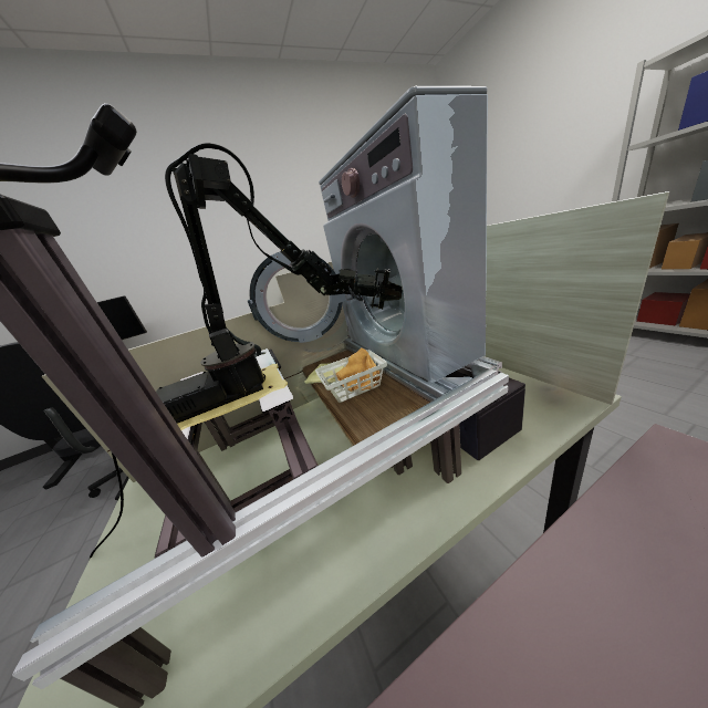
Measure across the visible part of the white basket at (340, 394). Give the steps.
True size ≈ 14.6 cm
Edges: (325, 386), (387, 364)
Size in the image = √((387 − 325)² + (386 − 364)²) = 66 px
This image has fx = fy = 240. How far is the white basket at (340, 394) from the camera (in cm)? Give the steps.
Distance from the camera = focal length × true size ÷ size in the image = 240 × 14.6 ÷ 66 = 53.1 cm
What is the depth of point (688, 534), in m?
0.329
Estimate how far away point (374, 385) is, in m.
0.582
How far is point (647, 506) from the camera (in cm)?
36.7
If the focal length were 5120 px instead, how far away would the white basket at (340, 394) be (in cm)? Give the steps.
Distance from the camera = focal length × true size ÷ size in the image = 5120 × 14.6 ÷ 66 = 1132.6 cm
